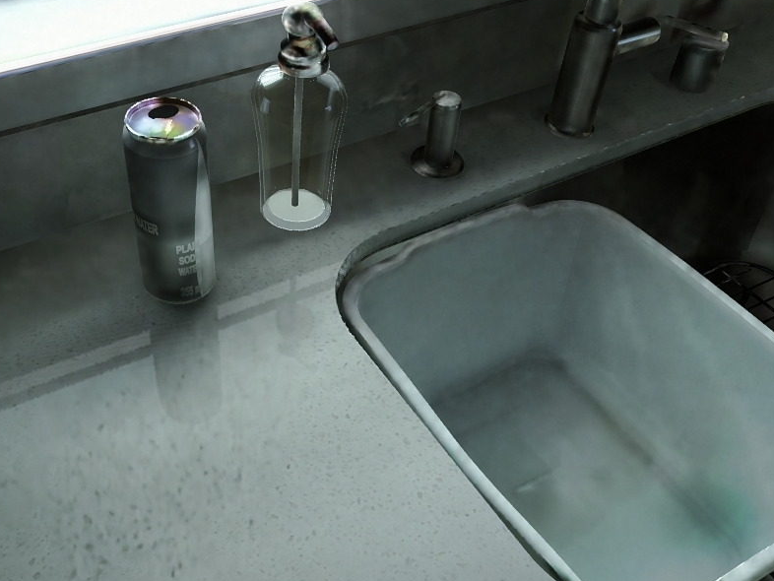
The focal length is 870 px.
The actual length of the tall can is close to 15.9cm.
The span of the clear soap bottle at pixel (x=290, y=146) along its longest direction is 19.3cm.
The breadth of the clear soap bottle at pixel (x=290, y=146) is about 7.4cm.
Between the tall can and the clear soap bottle at pixel (x=290, y=146), the more distant from the lens is the clear soap bottle.
The estimated width of the tall can is 5.7cm.
The black wire grid at pixel (x=764, y=302) has a depth from the camera of 102.5cm.
